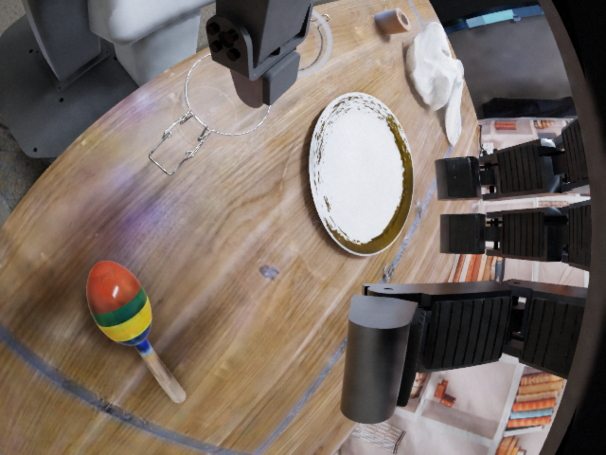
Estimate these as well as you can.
Report the depth value at the tape roll located at (385, 24). Give it in centimeters. A rough figure will do. 39 centimetres.
Which one is more distant from the lens: the clear jar located at (207, 125) or the white cloth located at (426, 47)? The white cloth.
how far away is the white plate located at (381, 178) from the camera in this shot
Give it in centimeters. A rough figure will do. 43 centimetres.
From the camera's point of view, is point (157, 275) more than 12 centimetres away? Yes or no? Yes.
